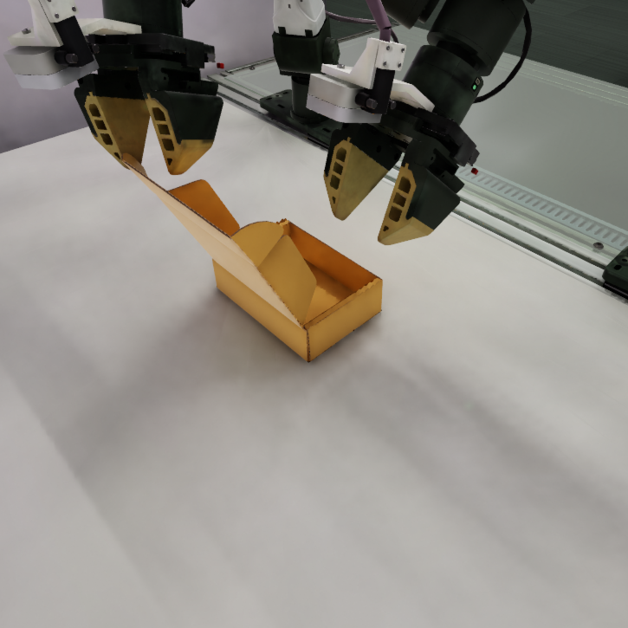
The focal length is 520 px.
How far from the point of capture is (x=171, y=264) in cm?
59.7

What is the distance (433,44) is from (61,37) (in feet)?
0.864

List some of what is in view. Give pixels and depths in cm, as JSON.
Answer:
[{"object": "orange cardboard box", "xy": [317, 306], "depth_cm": 53.6}]

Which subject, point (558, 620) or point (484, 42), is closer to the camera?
point (558, 620)

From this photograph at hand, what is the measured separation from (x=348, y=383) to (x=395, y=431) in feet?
0.210

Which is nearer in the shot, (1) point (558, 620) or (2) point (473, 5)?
(1) point (558, 620)

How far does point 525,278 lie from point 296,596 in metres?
0.401

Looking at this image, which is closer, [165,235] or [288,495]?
[288,495]

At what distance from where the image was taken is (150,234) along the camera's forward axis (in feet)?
2.104

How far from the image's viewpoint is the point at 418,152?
0.363 metres

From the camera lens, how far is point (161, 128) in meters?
0.407

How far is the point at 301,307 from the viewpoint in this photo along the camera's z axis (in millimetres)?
450

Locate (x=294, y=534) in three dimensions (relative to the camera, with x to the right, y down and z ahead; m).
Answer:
(-0.013, 0.157, 0.369)

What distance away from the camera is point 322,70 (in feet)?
1.172

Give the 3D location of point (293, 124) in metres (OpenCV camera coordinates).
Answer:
(-0.031, -0.303, 0.832)

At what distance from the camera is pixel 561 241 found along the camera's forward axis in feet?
2.009

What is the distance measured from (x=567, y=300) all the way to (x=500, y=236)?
0.420ft

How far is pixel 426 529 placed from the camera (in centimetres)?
36.6
